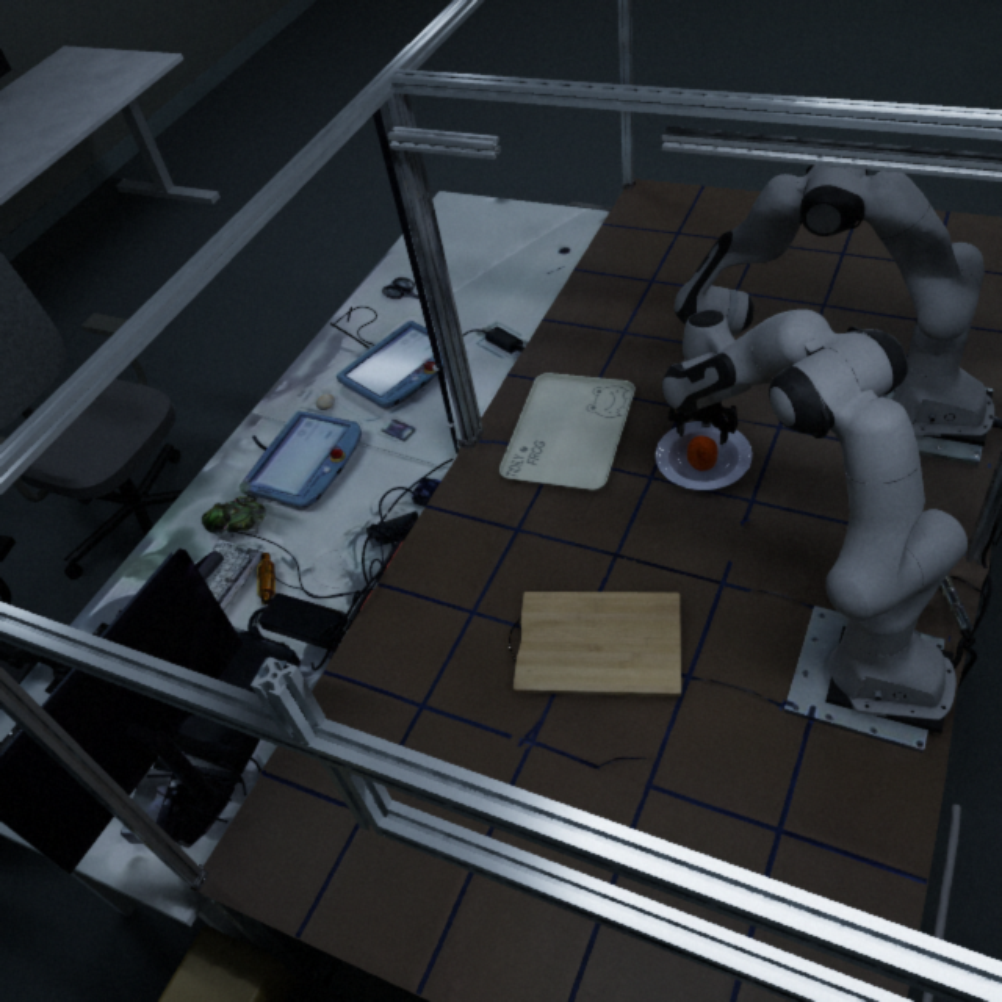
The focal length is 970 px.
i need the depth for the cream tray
2.35 m.

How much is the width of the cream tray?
0.27 m.

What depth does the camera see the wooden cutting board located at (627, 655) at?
1.95 m.

